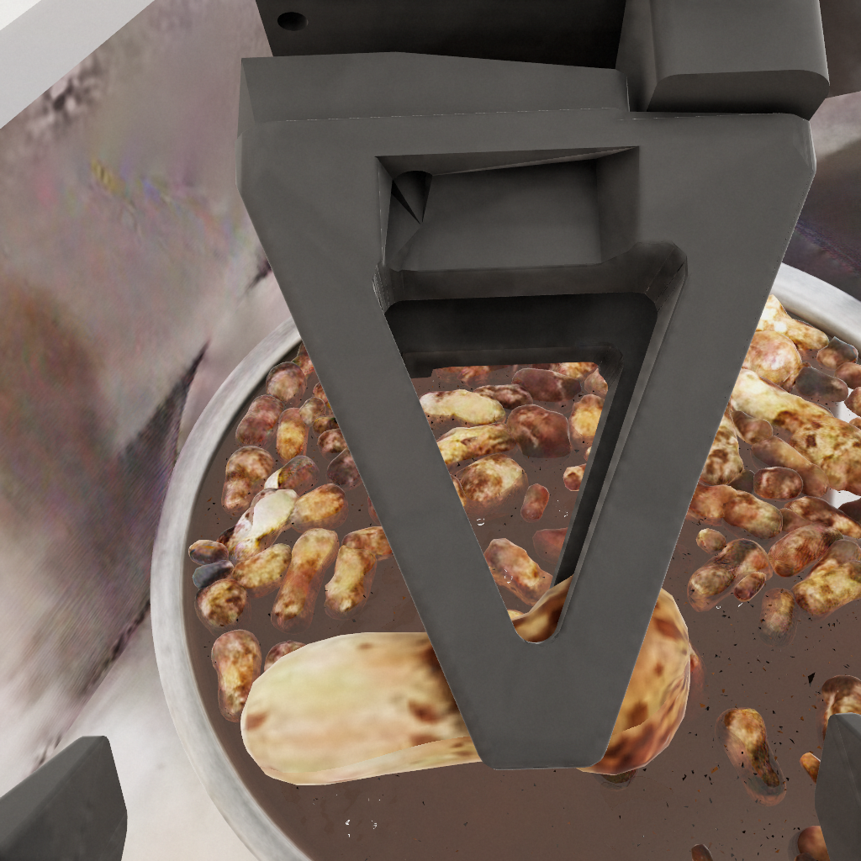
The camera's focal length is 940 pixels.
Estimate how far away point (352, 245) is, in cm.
10.8
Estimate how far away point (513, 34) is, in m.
0.129
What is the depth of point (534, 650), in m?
0.113
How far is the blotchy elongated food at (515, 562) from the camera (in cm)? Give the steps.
Physical size ≈ 3.5 cm
Opposite edges: (488, 548), (537, 574)
Size in pixels = √((537 − 488)² + (574 − 548)²) = 55 px
Distance = focal length × physical size / size in pixels = 940 × 3.5 / 55 = 59.8 cm
